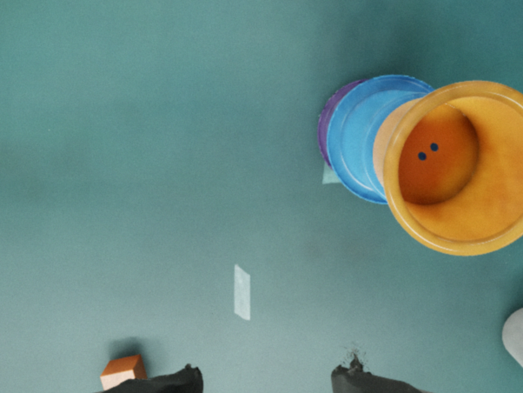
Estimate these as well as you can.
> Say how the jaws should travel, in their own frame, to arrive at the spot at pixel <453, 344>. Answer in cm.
13.8 to the right / 10.9 down / 25.0 forward
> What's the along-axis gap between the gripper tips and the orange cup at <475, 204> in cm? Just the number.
7.8
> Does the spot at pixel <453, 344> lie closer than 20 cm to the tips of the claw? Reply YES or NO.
NO.
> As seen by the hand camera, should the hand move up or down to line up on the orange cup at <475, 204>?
up
